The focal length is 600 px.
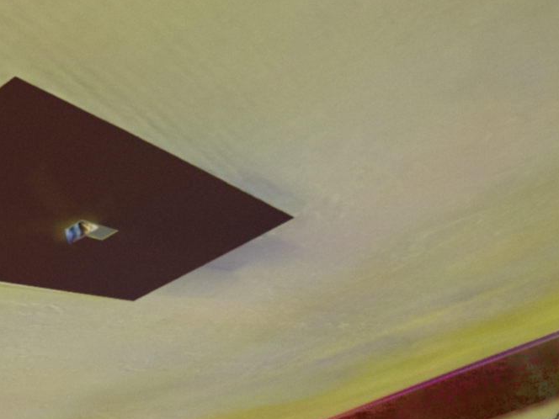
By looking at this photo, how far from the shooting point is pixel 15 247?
0.569 feet

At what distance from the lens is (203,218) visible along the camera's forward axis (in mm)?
196

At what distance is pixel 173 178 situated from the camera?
167 millimetres

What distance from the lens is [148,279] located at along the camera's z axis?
0.753ft

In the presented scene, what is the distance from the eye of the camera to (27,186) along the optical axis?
0.148 metres

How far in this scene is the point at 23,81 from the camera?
0.116 meters

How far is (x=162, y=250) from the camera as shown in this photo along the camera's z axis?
209 millimetres

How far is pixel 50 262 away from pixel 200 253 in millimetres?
54

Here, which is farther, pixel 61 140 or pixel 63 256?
pixel 63 256

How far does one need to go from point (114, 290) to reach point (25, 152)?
4.04 inches

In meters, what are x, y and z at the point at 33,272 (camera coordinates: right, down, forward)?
(-0.079, 0.020, 0.192)

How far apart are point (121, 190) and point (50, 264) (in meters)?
0.046

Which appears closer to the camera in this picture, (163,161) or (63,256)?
(163,161)

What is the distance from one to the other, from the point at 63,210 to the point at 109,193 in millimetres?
14

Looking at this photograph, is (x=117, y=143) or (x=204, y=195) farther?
(x=204, y=195)

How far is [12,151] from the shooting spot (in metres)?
0.133

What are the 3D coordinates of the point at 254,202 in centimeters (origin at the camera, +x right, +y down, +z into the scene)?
(-0.8, -0.2, 19.7)

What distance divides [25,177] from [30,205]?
14mm

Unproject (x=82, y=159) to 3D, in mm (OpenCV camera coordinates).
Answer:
(-48, -12, 145)

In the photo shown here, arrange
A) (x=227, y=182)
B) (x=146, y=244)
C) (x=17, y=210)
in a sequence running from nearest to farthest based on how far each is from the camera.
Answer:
(x=17, y=210)
(x=227, y=182)
(x=146, y=244)

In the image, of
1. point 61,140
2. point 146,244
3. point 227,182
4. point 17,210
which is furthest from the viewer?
point 146,244

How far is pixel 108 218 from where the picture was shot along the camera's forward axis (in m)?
0.175

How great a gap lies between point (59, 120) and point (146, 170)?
0.108ft
